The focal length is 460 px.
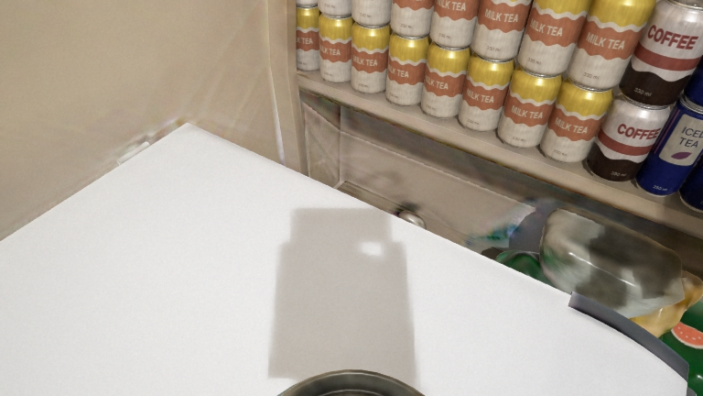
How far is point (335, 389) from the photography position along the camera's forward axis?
12.2 centimetres

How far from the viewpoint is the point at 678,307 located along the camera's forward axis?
2.601 ft

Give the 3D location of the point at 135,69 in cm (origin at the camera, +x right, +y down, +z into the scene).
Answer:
(-28.6, -17.1, 61.2)

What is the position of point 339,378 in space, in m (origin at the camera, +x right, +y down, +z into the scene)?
(-0.003, 0.047, 0.120)

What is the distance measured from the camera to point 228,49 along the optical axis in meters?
0.739

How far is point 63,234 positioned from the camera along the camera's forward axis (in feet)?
1.648

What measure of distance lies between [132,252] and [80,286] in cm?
5.6

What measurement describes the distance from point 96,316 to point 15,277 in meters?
0.109

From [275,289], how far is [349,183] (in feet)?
2.712

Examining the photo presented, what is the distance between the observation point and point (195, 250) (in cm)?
48.5

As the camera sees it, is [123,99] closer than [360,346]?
No

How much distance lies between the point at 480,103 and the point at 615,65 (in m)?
0.177

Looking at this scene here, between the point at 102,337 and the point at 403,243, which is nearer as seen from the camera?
the point at 102,337

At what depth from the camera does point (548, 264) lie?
0.824 metres

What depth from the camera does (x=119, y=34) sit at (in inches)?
22.59

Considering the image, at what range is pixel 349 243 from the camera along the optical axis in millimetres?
493

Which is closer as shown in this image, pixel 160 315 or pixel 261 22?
pixel 160 315
